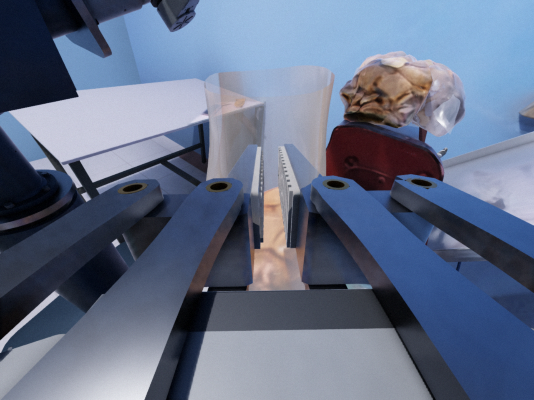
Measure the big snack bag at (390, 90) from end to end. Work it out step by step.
True span ≈ 13.5 cm
Opposite edges: (345, 84), (427, 95)
Span in the image = √((427 − 345)² + (95 − 84)²) = 83 px
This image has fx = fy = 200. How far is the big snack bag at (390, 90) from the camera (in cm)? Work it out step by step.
Depth = focal length × true span ÷ span in the image = 200 × 13.5 ÷ 83 = 32.5 cm
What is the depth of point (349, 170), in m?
0.385
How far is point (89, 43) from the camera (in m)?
0.366
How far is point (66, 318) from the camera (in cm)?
71.7
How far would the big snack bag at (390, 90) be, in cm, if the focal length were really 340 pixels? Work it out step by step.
Depth = focal length × true span ÷ span in the image = 340 × 13.5 ÷ 83 = 55.3 cm
